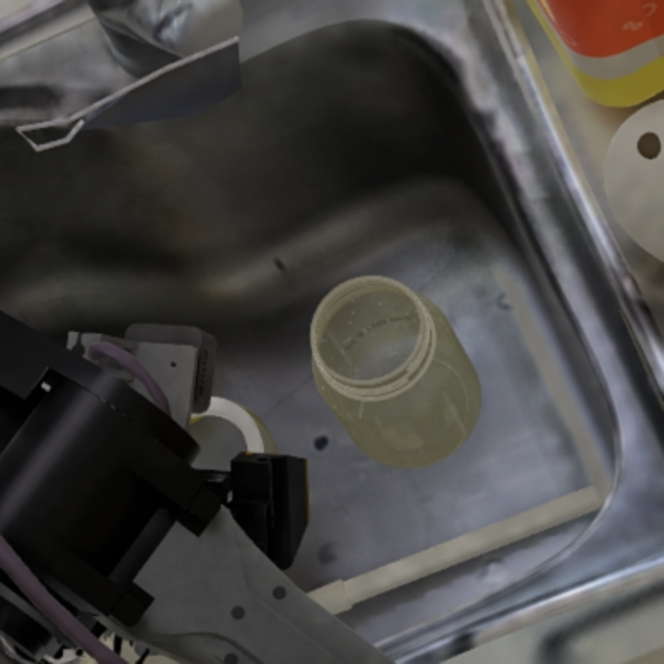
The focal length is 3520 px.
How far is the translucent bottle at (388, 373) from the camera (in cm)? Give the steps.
True span ≈ 7.3 cm
Endpoints: (330, 406), (456, 335)
Span in pixels = √((456 - 330)² + (406 - 335)²) = 145 px
Depth = focal length × true span / span in pixels = 3520 × 7.3 / 145 = 177.2 cm
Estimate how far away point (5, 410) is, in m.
1.42
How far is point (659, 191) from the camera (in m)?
1.58
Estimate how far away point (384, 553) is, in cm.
183.9
